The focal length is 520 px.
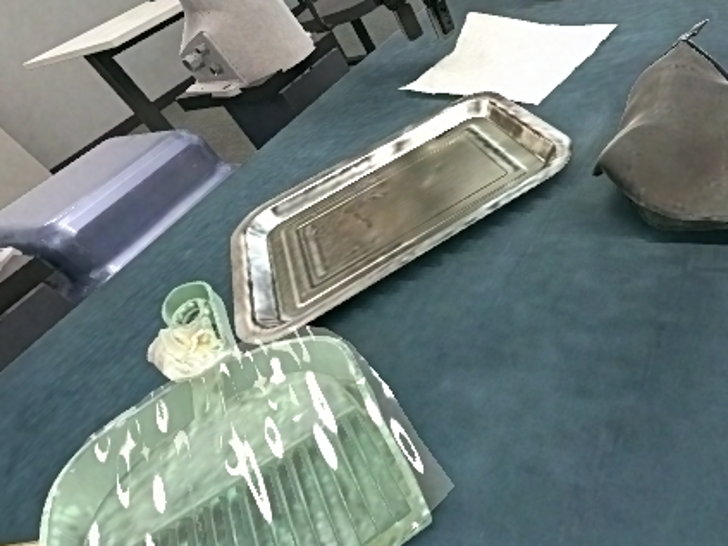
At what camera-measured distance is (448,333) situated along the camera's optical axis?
0.984 ft

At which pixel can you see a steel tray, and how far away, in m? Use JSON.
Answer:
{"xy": [450, 176], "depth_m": 0.414}

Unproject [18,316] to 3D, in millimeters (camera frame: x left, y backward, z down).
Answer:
(293, -640, 33)

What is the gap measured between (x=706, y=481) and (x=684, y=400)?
35mm

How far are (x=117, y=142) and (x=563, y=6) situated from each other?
0.640 meters

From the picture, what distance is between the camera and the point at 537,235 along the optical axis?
0.315 m

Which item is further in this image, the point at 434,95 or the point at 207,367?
the point at 434,95

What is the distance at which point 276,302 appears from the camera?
408 mm

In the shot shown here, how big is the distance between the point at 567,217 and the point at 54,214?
61.0cm

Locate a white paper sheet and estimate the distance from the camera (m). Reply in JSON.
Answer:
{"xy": [524, 47], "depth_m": 0.525}

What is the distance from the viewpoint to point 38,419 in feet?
1.499

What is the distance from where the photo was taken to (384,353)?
317 mm

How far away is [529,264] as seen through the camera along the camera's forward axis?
302 mm

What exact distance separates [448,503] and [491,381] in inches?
2.32

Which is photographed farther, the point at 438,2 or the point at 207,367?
the point at 438,2

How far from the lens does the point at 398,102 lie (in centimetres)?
58.3

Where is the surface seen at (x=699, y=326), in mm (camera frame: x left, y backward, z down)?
(-159, -211, 27)

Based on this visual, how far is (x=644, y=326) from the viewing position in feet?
0.750

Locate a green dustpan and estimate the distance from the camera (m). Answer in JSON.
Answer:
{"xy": [300, 414], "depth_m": 0.274}
